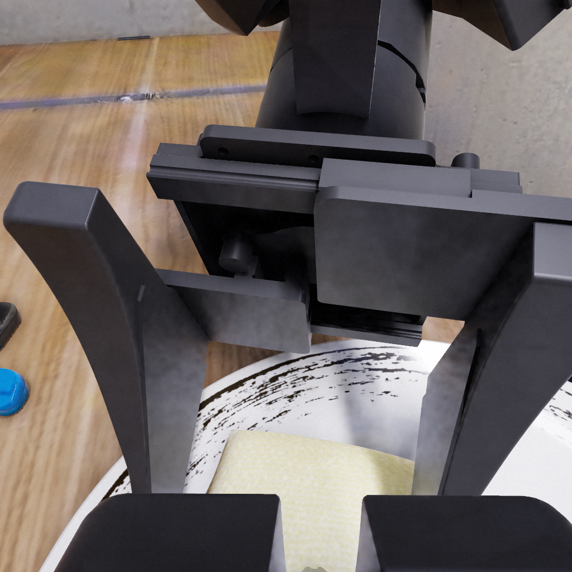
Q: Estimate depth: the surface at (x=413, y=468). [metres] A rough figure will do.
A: 0.18 m
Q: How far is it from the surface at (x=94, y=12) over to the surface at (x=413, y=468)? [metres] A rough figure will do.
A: 0.71 m
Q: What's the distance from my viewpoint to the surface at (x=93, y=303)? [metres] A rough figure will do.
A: 0.11 m
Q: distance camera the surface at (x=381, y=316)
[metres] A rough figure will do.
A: 0.17 m
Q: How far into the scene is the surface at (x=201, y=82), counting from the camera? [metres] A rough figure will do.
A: 0.53 m
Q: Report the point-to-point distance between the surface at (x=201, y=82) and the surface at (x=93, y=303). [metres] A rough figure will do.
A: 0.48 m
